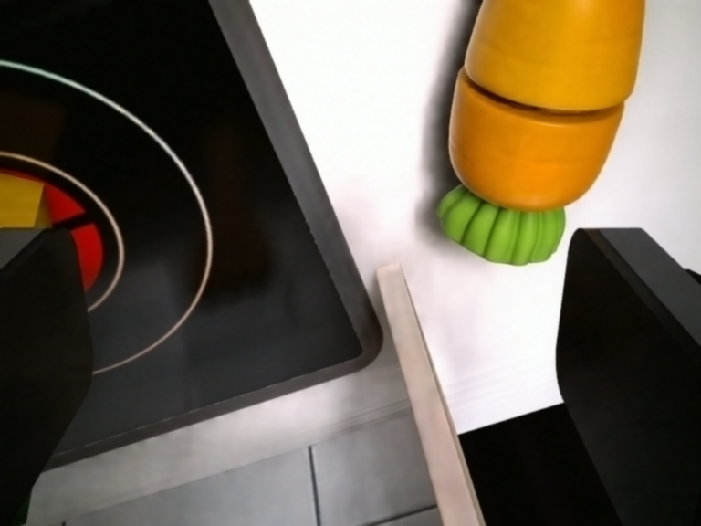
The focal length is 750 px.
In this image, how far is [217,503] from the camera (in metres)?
0.27

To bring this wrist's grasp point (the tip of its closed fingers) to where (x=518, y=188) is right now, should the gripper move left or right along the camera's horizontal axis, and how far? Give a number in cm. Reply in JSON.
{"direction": "right", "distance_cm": 4.1}

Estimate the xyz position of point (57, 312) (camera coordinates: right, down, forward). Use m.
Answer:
(-0.032, 0.006, 0.083)

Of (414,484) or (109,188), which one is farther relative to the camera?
(414,484)

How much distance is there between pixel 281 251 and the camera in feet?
0.69

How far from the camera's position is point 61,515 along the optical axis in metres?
0.28

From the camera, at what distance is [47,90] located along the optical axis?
16.8 cm

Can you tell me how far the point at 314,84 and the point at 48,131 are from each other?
0.06 metres

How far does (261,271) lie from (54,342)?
5.19 inches

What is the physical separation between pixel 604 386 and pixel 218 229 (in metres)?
0.14

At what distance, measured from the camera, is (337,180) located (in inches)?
7.92

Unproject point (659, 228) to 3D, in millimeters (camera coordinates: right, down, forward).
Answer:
(96, -11, 233)

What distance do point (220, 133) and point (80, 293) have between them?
98 millimetres

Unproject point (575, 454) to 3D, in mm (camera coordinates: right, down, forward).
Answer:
(317, 269, 1056)

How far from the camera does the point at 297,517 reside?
0.857ft

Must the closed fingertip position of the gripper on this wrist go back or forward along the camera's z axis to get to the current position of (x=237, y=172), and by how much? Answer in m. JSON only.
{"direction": "forward", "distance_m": 0.101}

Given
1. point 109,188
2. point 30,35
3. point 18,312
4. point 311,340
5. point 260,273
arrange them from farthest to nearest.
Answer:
1. point 311,340
2. point 260,273
3. point 109,188
4. point 30,35
5. point 18,312

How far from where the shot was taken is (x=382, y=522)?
25.1cm

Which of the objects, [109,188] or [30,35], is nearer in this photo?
[30,35]

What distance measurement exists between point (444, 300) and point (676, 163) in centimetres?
7.9

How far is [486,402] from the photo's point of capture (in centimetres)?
28.0

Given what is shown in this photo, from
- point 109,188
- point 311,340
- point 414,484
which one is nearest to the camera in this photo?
point 109,188

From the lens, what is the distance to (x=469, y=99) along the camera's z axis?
16.3 centimetres

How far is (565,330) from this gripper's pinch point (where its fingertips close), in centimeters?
2.9

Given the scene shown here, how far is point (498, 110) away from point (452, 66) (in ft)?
0.10

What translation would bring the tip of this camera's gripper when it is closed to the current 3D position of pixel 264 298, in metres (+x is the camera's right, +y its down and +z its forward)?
(-0.022, 0.005, 0.132)

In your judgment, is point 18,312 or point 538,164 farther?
point 538,164
